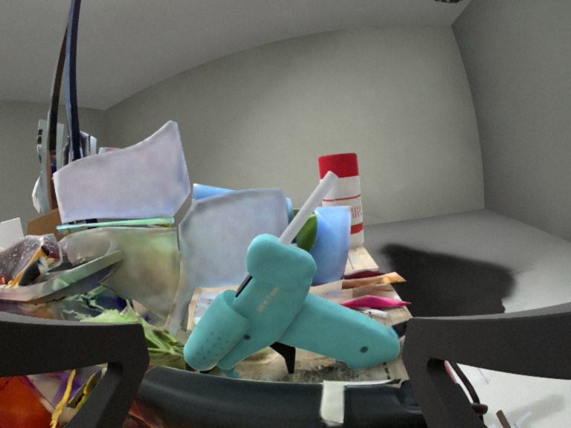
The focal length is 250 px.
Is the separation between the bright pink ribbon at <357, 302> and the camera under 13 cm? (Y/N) N
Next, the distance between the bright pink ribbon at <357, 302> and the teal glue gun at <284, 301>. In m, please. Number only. 0.135
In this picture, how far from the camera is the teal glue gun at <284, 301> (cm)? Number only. 15.2
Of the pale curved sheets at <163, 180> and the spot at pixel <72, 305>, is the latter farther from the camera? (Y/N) N
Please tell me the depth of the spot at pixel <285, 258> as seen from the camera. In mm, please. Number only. 145
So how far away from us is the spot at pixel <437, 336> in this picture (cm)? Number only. 4.7
